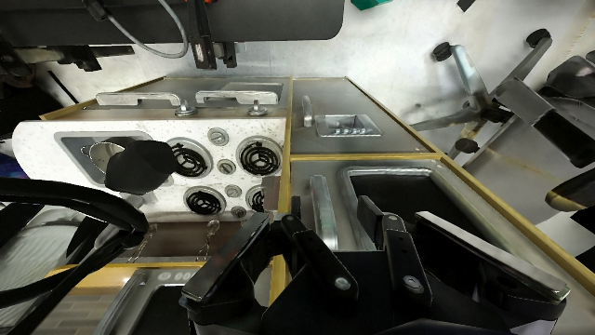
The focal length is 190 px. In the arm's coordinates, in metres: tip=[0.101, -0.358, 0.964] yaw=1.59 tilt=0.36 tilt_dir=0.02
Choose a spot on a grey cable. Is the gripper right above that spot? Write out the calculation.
Grey cable: at (181, 27)
Spot straight below the gripper: (301, 65)
Error right in the picture ≈ -0.156 m
Error up in the picture ≈ 0.129 m
Picture right, in the arm's axes = (cos(yaw), sin(yaw)) = (cos(1.59), sin(1.59)) = (-0.019, 1.000)
Picture up, in the arm's axes = (-sin(yaw), cos(yaw)) = (-1.000, -0.019)
Move = error right × picture right + error up × picture up = -0.156 × (-0.019, 1.000) + 0.129 × (-1.000, -0.019) = (-0.126, -0.158) m
New position = tip + move = (0.101, -0.358) + (-0.126, -0.158) = (-0.025, -0.516) m
Length of the move = √((-0.126)² + (-0.158)²) = 0.202 m
Lined up (within 0.02 m)? 0.202 ≥ 0.02, so no
